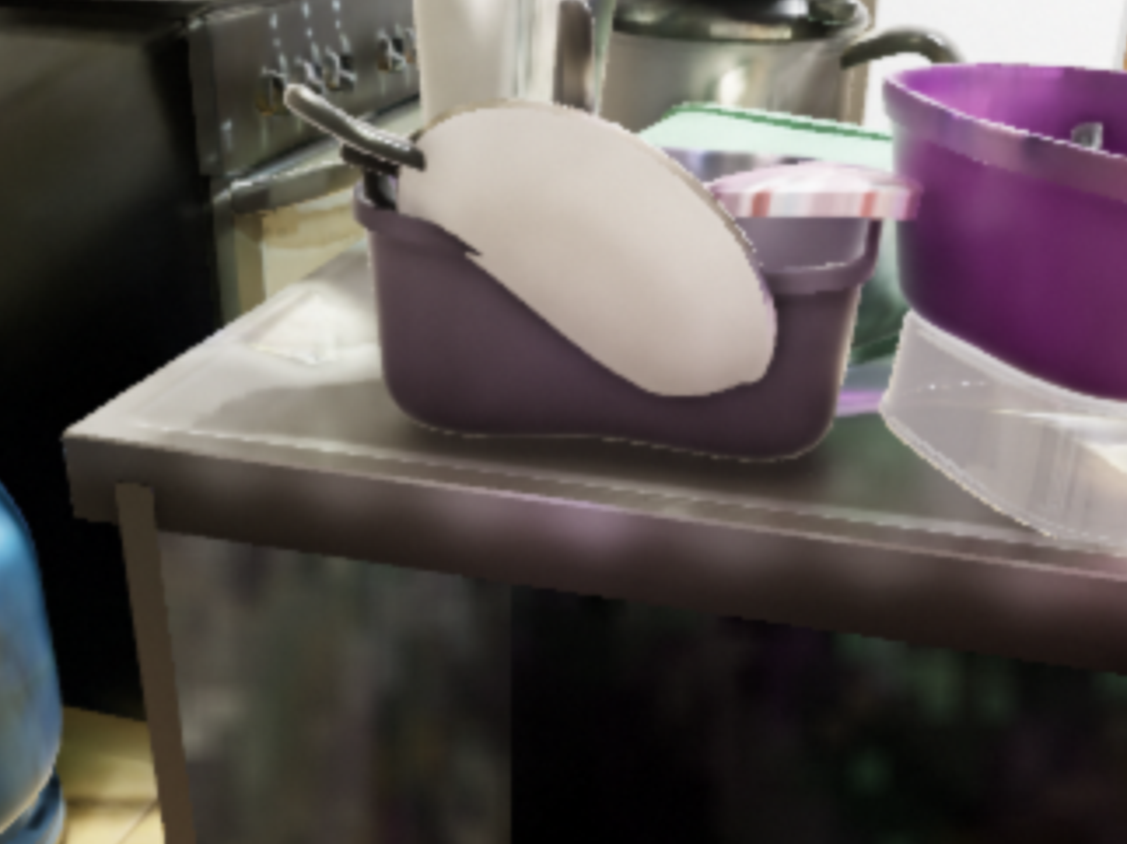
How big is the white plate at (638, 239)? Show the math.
Actual span ~ 13.6 cm
Edges: (441, 113), (769, 361)
Apparent span = sqrt((769 - 441)**2 + (361 - 113)**2) = 411 px
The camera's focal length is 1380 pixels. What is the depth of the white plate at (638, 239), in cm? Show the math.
Distance from the camera = focal length * actual span / apparent span = 1380 * 13.6 / 411 = 45.7 cm
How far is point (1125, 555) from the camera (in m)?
0.435
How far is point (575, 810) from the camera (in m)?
1.079
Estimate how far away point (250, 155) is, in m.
1.324
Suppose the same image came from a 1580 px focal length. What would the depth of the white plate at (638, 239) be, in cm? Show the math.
Distance from the camera = focal length * actual span / apparent span = 1580 * 13.6 / 411 = 52.3 cm
